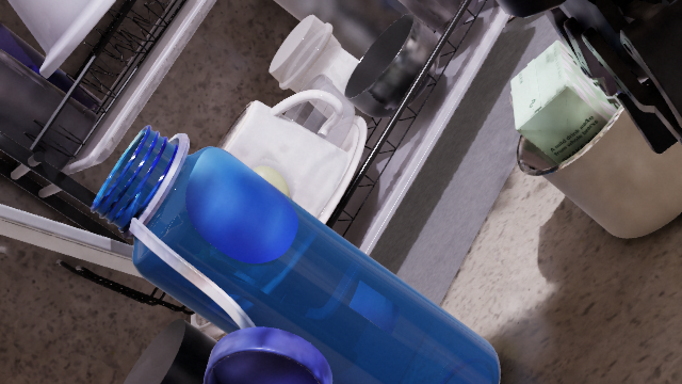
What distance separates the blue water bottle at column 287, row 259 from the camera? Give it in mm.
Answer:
Around 576 mm.
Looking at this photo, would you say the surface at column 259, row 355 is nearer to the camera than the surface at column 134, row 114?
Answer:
Yes
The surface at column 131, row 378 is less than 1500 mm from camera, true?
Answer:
Yes
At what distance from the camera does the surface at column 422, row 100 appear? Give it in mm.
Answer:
Roughly 983 mm.
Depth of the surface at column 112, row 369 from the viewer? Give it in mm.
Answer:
Around 1005 mm.
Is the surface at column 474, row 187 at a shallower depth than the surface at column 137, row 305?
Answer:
Yes
